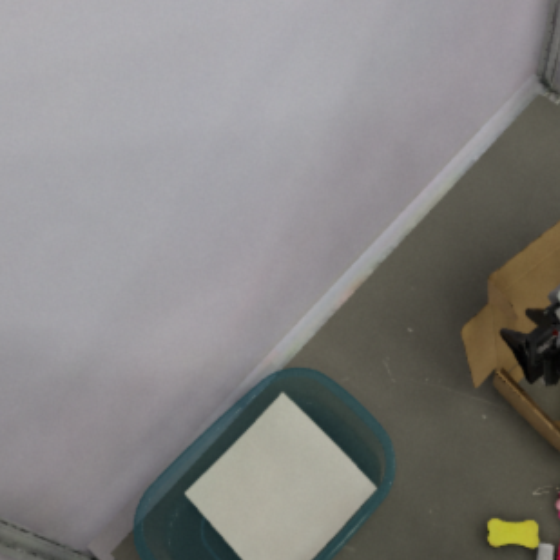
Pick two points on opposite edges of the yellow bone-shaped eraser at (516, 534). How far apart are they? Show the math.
Actual span ~ 7.1 cm
Endpoints: (487, 533), (538, 535)
Span in pixels = sqrt((538 - 487)**2 + (535 - 533)**2) = 51 px
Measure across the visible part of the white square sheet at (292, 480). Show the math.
Actual span ~ 21.0 cm
Endpoints: (229, 545), (332, 440)
Span in pixels = sqrt((332 - 229)**2 + (545 - 440)**2) = 147 px
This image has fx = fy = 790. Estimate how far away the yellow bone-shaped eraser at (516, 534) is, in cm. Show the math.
Depth = focal length * actual span / span in pixels = 790 * 7.1 / 51 = 110.0 cm
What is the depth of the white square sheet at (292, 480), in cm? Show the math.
Depth = focal length * actual span / span in pixels = 790 * 21.0 / 147 = 112.9 cm
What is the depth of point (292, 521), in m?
1.161
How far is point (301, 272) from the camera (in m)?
1.247
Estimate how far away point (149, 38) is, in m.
0.703
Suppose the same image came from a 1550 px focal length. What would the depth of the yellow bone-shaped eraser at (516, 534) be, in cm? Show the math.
Depth = focal length * actual span / span in pixels = 1550 * 7.1 / 51 = 215.8 cm
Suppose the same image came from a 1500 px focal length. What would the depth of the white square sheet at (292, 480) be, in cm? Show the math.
Depth = focal length * actual span / span in pixels = 1500 * 21.0 / 147 = 214.3 cm
